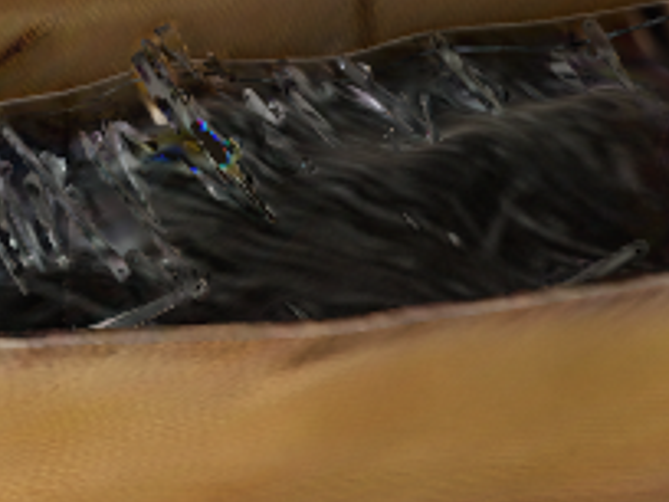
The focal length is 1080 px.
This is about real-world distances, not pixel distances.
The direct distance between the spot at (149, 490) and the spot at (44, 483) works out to three centimetres.
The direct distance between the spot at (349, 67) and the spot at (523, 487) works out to sixteen centimetres.
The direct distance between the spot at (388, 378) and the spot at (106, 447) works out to eight centimetres.
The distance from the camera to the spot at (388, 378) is twenty-five centimetres.
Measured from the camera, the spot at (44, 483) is twenty-nine centimetres away.
